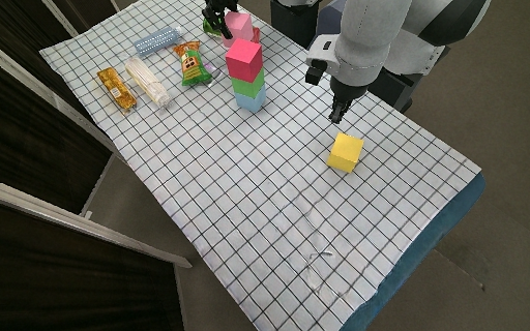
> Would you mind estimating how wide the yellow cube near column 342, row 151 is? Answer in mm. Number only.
70
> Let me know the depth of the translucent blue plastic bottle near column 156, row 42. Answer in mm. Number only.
958
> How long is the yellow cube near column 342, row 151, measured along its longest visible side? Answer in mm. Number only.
98
